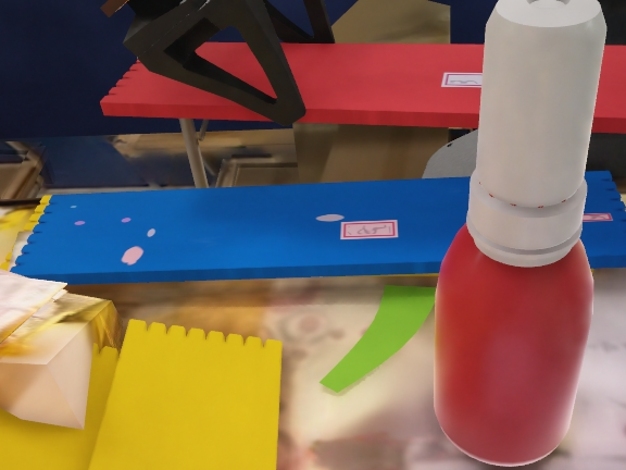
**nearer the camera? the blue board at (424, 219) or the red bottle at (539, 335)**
red bottle

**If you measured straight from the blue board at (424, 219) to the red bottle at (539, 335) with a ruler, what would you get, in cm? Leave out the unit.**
15.7

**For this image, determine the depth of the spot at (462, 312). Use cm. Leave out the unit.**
26.5

